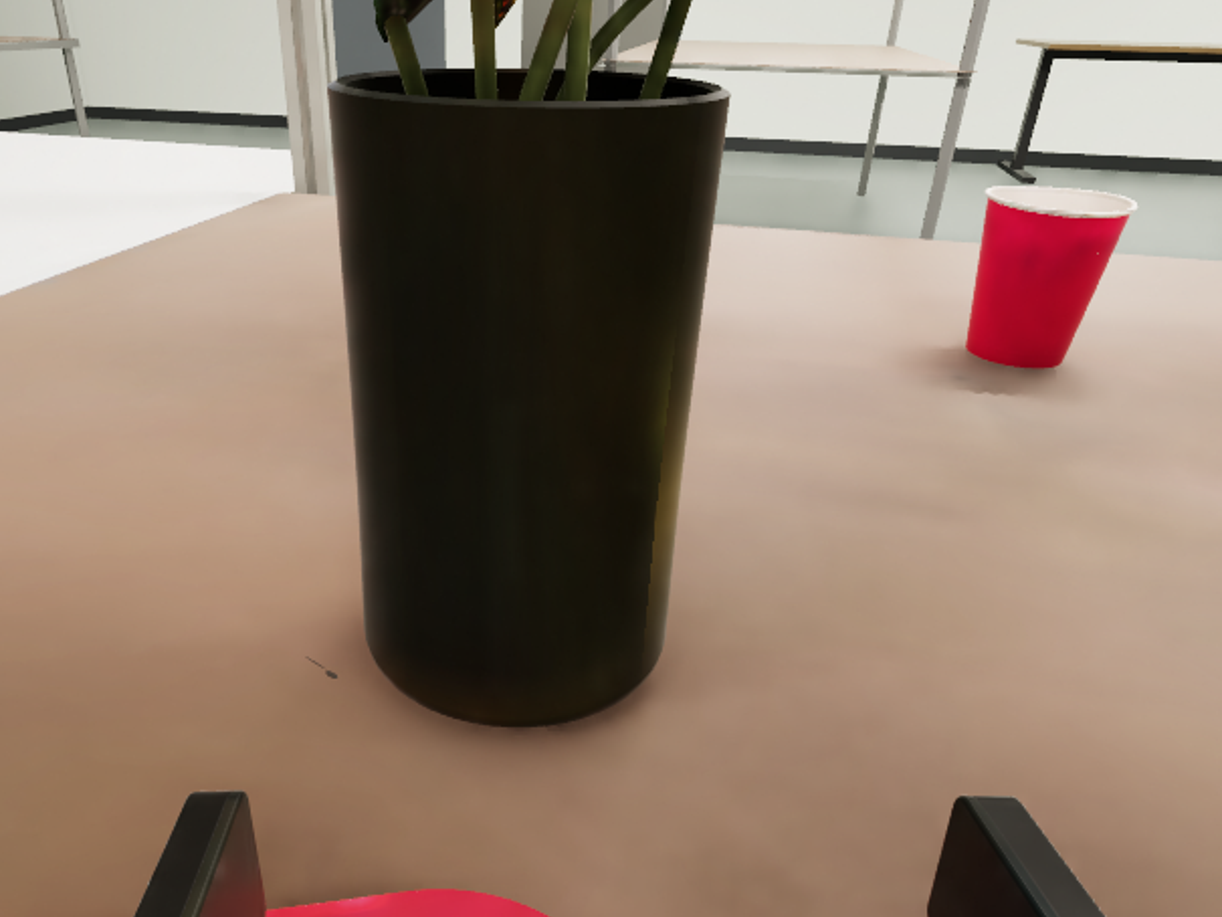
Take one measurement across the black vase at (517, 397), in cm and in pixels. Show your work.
Physical size ≈ 8.5 cm
Edges: (351, 397), (690, 397)
Size in the image = 690 − 351 = 339 px
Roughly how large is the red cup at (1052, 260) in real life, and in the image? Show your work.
Physical size ≈ 10.6 cm
Edges: (1038, 367), (1063, 188)
Size in the image = √((1063 − 1038)² + (367 − 188)²) = 181 px
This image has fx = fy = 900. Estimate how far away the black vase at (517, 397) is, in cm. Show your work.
Distance from the camera = focal length × physical size ÷ size in the image = 900 × 8.5 ÷ 339 = 22.6 cm
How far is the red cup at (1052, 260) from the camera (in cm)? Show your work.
Distance from the camera = focal length × physical size ÷ size in the image = 900 × 10.6 ÷ 181 = 52.7 cm
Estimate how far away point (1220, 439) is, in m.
0.427
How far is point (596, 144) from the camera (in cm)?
17.6
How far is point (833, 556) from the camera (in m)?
0.331
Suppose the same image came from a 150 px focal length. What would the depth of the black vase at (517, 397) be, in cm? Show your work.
Distance from the camera = focal length × physical size ÷ size in the image = 150 × 8.5 ÷ 339 = 3.8 cm
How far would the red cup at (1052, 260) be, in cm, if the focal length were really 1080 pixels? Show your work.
Distance from the camera = focal length × physical size ÷ size in the image = 1080 × 10.6 ÷ 181 = 63.2 cm
